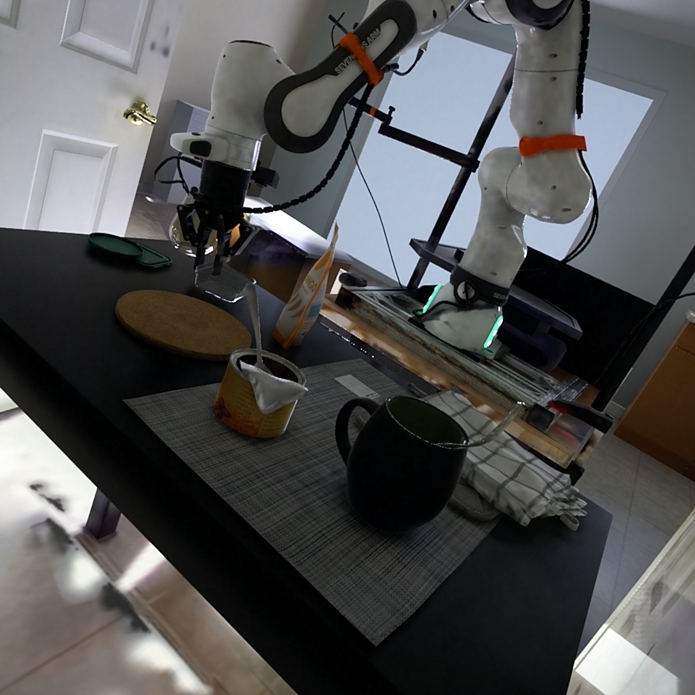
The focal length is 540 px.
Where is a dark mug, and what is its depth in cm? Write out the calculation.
Location: (386, 469)
Edge pixels: (402, 395), (402, 533)
Size in pixels = 533 − 395 = 138 px
True size ≈ 13.0 cm
Depth = focal length × true size / size in pixels = 540 × 13.0 / 138 = 50.9 cm
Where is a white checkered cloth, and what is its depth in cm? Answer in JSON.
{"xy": [502, 458], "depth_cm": 69.0}
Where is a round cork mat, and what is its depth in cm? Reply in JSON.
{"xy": [196, 319], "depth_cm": 76.2}
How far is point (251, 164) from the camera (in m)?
0.851
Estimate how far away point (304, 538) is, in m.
0.465
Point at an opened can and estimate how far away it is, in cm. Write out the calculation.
Location: (247, 408)
Edge pixels: (221, 381), (294, 407)
Size in pixels = √((294 − 221)² + (407 − 381)²) = 77 px
True size ≈ 8.1 cm
Depth = focal length × true size / size in pixels = 540 × 8.1 / 77 = 56.8 cm
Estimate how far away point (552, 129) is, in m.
0.924
